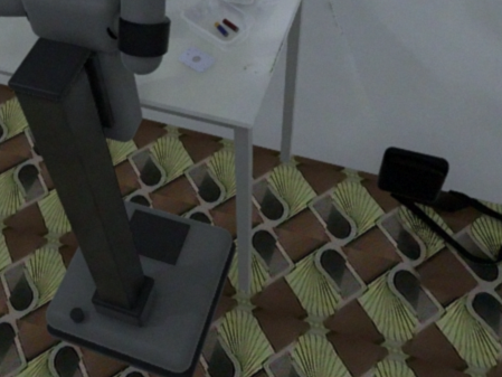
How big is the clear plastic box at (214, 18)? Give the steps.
Physical size ≈ 16.9 cm
Edge pixels: (191, 4), (245, 38)
Size in the image = √((245 - 191)² + (38 - 4)²) = 64 px
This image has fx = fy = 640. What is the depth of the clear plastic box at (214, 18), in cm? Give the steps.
Distance from the camera = focal length × physical size / size in the image = 640 × 16.9 / 64 = 169.0 cm
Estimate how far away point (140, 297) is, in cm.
185.8
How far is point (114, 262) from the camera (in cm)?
161.6
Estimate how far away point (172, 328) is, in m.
1.874
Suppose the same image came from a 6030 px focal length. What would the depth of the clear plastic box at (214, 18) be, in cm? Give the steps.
Distance from the camera = focal length × physical size / size in the image = 6030 × 16.9 / 64 = 1592.3 cm
